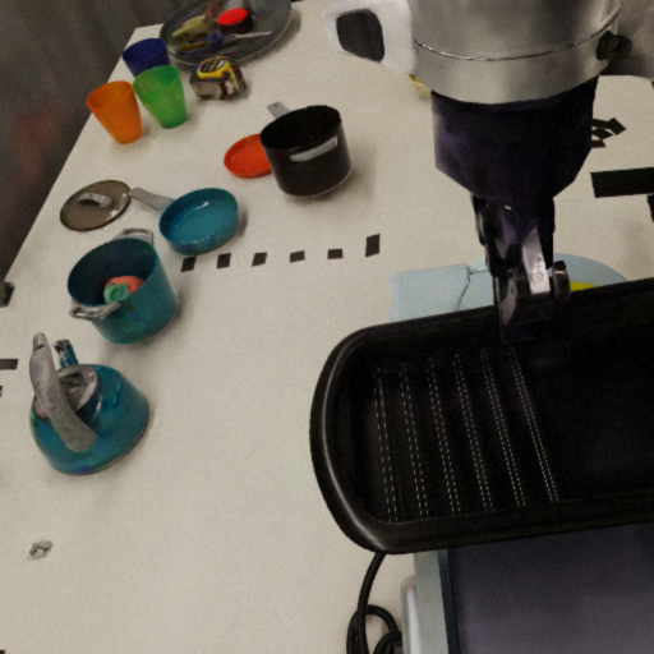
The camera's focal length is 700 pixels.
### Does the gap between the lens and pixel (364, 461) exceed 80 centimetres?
No.

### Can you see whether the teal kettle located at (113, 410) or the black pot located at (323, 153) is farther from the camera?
The black pot.

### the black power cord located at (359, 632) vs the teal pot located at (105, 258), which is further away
The teal pot.

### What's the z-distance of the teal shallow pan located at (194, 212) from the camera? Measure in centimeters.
100.4 centimetres.

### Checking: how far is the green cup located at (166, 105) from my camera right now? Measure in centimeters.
112.3 centimetres.

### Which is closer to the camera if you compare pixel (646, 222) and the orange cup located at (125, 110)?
Pixel (646, 222).

